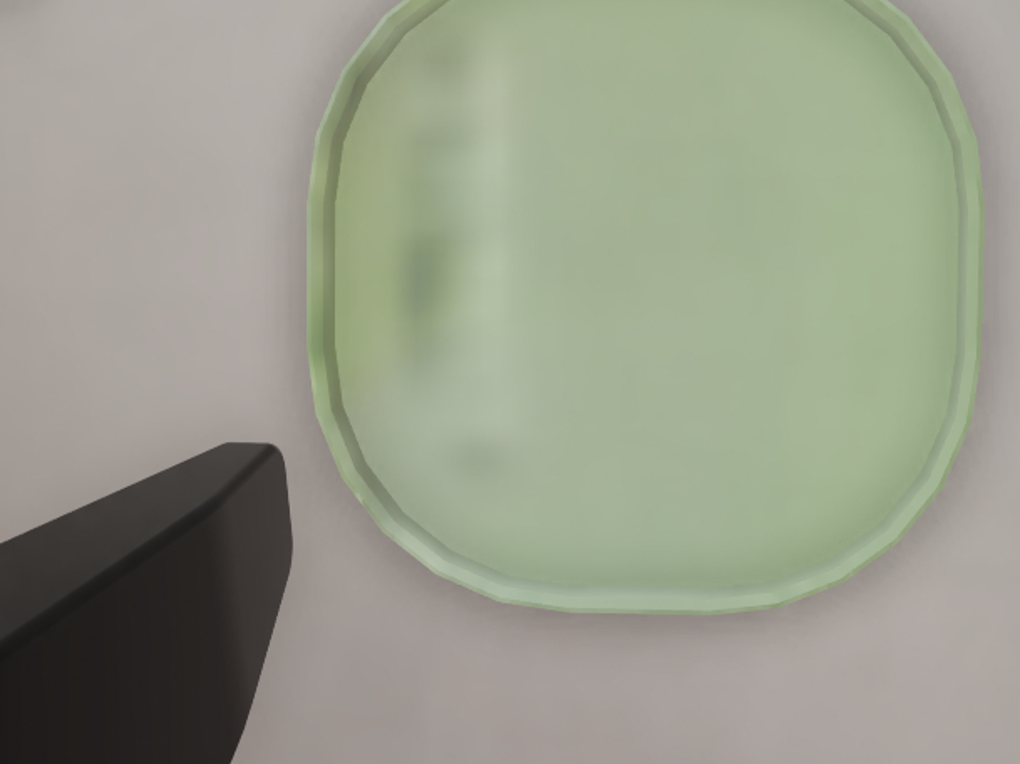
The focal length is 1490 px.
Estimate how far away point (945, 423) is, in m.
0.147
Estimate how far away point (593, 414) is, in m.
0.150
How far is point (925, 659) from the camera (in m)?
0.152
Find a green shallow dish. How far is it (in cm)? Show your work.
Position in the image: (672, 320)
Opposite edges: (306, 275), (983, 275)
Apparent size = 983 - 306 = 677 px
Real size ≈ 6.7 cm
Distance = focal length × real size / apparent size = 1490 × 6.7 / 677 = 14.7 cm
